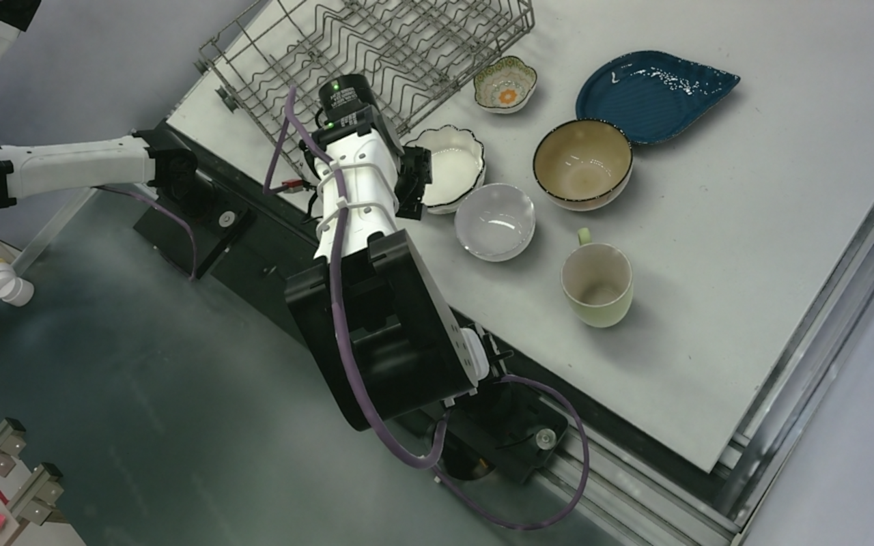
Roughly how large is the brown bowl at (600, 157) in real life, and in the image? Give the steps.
Real size ≈ 13.2 cm
Opposite edges: (532, 164), (632, 164)
Size in pixels = 632 − 532 = 100 px
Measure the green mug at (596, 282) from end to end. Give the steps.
Real size ≈ 9.6 cm
Opposite edges: (580, 318), (614, 245)
Size in pixels = √((614 − 580)² + (318 − 245)²) = 81 px
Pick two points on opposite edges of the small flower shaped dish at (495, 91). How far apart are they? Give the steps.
Real size ≈ 9.6 cm
Opposite edges: (482, 107), (525, 64)
Size in pixels = √((525 − 482)² + (107 − 64)²) = 61 px
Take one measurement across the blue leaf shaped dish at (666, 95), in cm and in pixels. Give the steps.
Real size ≈ 17.4 cm
Opposite edges: (587, 78), (703, 114)
Size in pixels = √((703 − 587)² + (114 − 78)²) = 121 px
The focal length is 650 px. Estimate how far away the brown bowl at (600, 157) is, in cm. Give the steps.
Distance from the camera = focal length × real size ÷ size in pixels = 650 × 13.2 ÷ 100 = 85.8 cm
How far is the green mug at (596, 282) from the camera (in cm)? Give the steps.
Distance from the camera = focal length × real size ÷ size in pixels = 650 × 9.6 ÷ 81 = 77.0 cm
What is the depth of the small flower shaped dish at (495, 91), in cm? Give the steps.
Distance from the camera = focal length × real size ÷ size in pixels = 650 × 9.6 ÷ 61 = 102.3 cm
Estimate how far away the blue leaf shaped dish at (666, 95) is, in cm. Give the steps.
Distance from the camera = focal length × real size ÷ size in pixels = 650 × 17.4 ÷ 121 = 93.5 cm
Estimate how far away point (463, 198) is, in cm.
92.8
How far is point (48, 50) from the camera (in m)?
1.086
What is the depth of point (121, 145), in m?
0.941
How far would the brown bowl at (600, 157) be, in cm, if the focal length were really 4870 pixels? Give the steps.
Distance from the camera = focal length × real size ÷ size in pixels = 4870 × 13.2 ÷ 100 = 642.8 cm
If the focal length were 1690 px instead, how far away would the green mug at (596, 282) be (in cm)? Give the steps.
Distance from the camera = focal length × real size ÷ size in pixels = 1690 × 9.6 ÷ 81 = 200.3 cm
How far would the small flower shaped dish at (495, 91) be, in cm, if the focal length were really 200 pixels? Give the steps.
Distance from the camera = focal length × real size ÷ size in pixels = 200 × 9.6 ÷ 61 = 31.5 cm
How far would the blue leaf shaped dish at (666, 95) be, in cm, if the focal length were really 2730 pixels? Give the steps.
Distance from the camera = focal length × real size ÷ size in pixels = 2730 × 17.4 ÷ 121 = 392.6 cm
